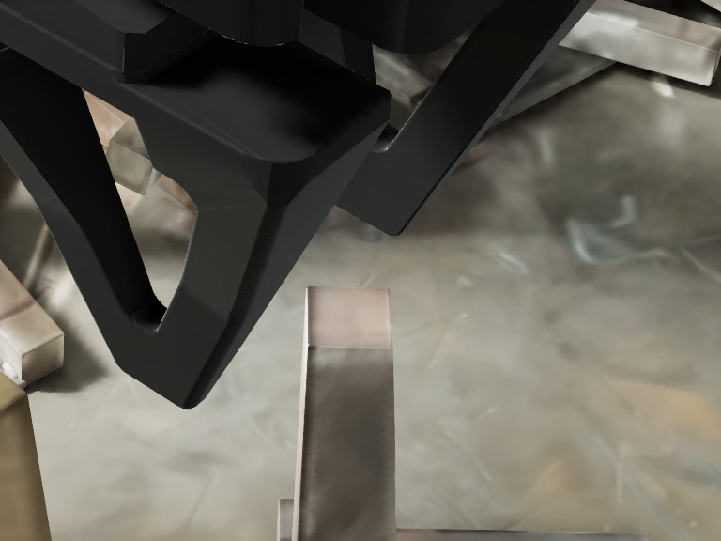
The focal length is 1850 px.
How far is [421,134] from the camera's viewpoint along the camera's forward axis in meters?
0.29

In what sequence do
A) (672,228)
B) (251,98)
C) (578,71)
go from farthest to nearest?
(578,71), (672,228), (251,98)

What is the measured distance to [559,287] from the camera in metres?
0.64

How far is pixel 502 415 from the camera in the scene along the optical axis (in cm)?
59.2

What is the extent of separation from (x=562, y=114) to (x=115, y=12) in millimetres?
514

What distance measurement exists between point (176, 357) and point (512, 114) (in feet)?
1.48

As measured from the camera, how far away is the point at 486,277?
0.64 metres

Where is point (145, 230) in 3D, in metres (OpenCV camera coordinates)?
(-0.075, -0.014, 0.644)

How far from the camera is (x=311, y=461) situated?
14.22 inches

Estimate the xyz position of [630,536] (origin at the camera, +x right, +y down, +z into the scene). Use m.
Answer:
(0.081, 0.080, 0.554)

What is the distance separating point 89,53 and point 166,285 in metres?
0.42

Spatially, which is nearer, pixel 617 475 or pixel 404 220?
pixel 404 220

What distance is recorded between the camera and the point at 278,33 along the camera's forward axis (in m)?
0.19

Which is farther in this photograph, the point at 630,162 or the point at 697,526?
the point at 630,162

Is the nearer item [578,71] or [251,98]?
[251,98]

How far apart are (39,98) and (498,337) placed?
39.0 centimetres

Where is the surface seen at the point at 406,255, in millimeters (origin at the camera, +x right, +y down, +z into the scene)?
(16, -5, 644)

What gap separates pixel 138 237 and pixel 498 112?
1.229 ft

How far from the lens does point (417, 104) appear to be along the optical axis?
66.9 centimetres

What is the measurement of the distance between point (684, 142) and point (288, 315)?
0.585 feet

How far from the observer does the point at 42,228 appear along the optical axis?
0.64m

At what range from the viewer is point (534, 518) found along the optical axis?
0.56 metres

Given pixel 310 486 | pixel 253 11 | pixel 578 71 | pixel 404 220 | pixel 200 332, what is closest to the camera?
pixel 253 11
